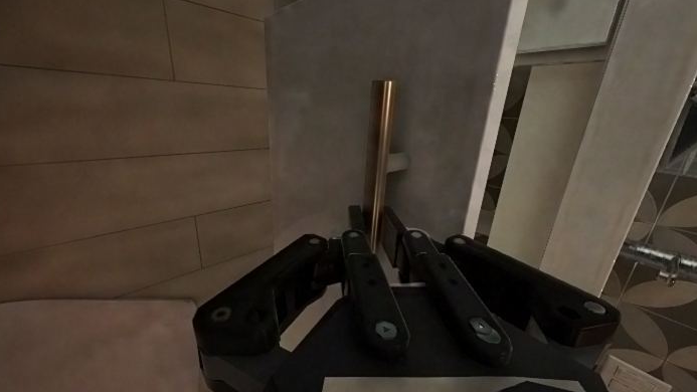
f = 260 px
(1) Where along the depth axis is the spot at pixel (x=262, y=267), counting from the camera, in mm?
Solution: 94
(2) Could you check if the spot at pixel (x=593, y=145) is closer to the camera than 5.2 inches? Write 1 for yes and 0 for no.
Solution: 0
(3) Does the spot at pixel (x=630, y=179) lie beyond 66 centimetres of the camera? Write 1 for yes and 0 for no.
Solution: 0
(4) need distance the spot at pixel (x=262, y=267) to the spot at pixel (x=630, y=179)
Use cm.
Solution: 41.6
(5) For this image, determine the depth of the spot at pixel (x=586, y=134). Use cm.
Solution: 31.9
